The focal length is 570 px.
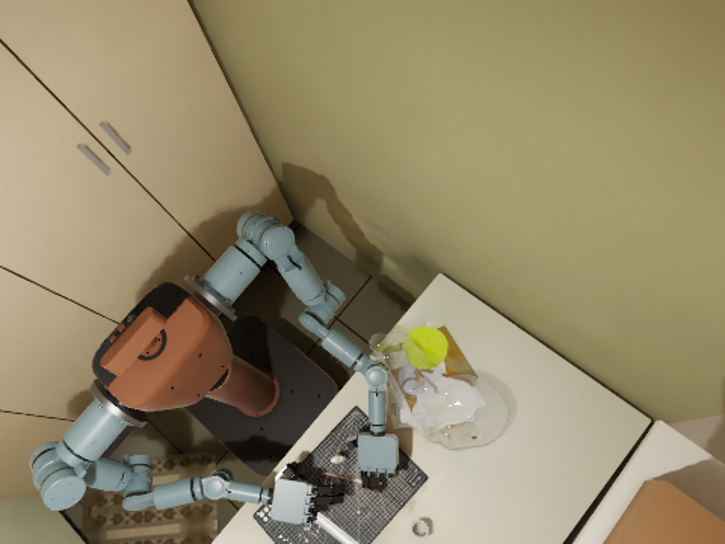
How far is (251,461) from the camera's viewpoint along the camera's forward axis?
7.078ft

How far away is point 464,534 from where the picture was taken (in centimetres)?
161.5

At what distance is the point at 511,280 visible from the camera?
1558 mm

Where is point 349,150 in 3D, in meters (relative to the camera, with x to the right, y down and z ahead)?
(-0.037, -0.337, 1.568)

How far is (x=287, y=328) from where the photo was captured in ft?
8.565

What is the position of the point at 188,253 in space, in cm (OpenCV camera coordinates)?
(-66.2, -7.2, 210.5)

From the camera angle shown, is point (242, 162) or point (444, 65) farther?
point (242, 162)

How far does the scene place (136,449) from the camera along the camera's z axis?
8.166ft

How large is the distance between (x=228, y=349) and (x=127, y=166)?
23.72 inches

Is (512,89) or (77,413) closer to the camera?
(512,89)

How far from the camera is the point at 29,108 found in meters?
1.225

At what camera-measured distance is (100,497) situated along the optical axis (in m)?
2.430

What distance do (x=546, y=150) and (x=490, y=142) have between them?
0.124 metres

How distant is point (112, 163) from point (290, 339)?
4.198 feet

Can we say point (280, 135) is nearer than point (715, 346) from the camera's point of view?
No

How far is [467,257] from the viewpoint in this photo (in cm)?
163.8

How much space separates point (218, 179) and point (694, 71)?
1581 mm
